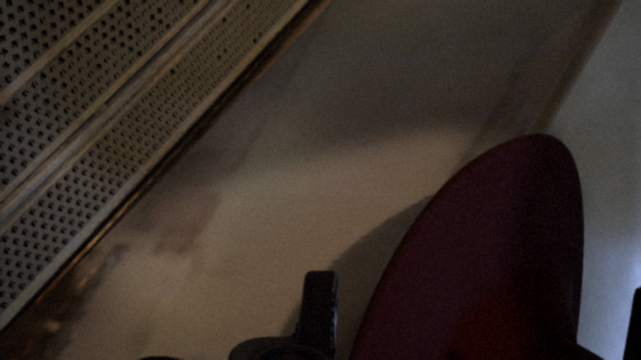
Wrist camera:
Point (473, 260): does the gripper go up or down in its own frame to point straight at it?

Down.

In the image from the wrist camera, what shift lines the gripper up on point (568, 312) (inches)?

Right by 2.2 inches, down by 2.3 inches.

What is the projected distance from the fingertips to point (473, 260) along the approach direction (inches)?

2.5 inches.

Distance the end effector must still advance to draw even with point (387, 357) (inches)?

0.8 inches.

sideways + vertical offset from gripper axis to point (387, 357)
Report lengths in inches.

Left by 0.8 inches, down by 1.0 inches.

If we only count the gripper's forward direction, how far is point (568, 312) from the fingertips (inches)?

4.7 inches.

